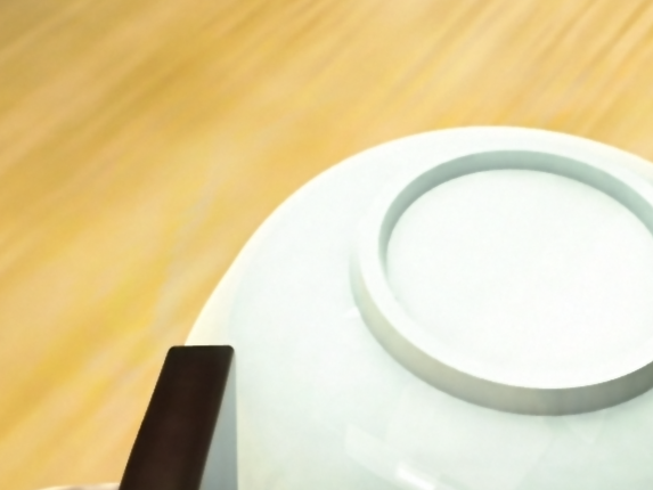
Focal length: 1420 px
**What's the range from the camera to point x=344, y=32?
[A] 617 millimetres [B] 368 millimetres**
B

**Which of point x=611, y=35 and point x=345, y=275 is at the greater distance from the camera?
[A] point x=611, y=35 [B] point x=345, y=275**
A

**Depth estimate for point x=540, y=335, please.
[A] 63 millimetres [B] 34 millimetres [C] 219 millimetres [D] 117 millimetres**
C

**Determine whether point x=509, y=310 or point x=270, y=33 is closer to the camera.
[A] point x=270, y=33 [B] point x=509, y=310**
B

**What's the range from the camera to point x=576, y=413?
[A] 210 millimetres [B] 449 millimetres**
A

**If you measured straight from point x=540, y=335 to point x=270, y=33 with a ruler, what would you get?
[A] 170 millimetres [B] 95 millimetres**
A

